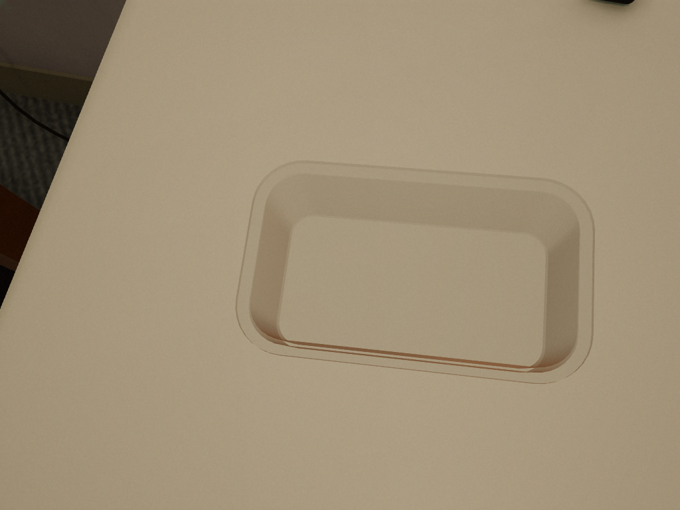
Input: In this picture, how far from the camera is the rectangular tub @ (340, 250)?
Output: roughly 21 centimetres
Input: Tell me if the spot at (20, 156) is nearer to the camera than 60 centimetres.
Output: no
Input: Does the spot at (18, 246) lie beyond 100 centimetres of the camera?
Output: no
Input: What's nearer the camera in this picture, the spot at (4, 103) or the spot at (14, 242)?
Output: the spot at (14, 242)
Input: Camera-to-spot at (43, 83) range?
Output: roughly 107 centimetres
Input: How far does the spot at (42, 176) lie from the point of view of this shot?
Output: roughly 109 centimetres
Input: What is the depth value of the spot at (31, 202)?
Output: roughly 108 centimetres
